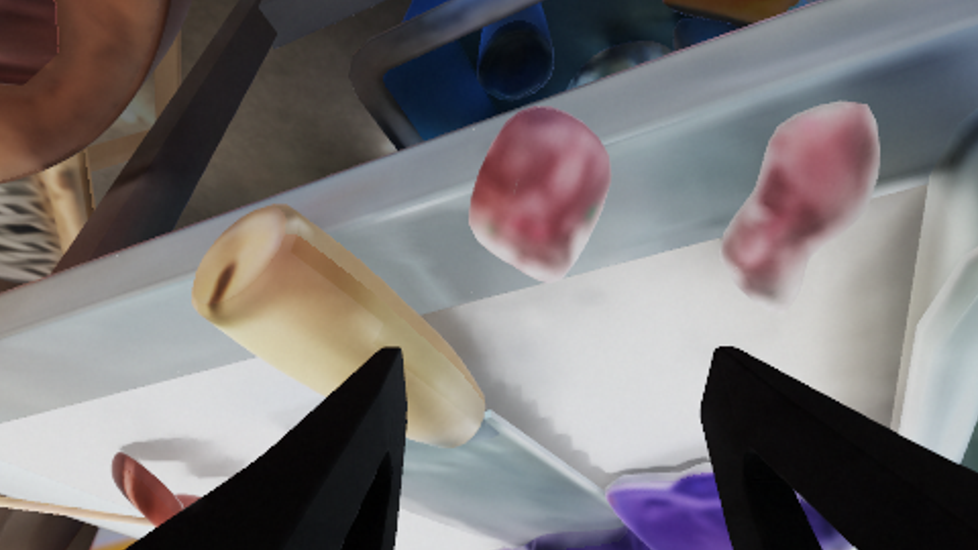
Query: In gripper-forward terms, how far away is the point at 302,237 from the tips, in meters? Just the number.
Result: 0.040
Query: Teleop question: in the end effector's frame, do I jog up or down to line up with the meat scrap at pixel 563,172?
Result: up
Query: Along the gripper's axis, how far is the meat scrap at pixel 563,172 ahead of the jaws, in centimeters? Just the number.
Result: 4.1
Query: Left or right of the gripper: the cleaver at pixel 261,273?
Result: left
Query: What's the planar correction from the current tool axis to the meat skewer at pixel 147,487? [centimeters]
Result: 14.4 left and 13.2 down
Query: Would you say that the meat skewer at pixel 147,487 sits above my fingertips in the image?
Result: Nope.
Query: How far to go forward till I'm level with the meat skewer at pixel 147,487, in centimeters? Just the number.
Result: 8.2
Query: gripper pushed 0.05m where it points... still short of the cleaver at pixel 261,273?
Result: Nope.
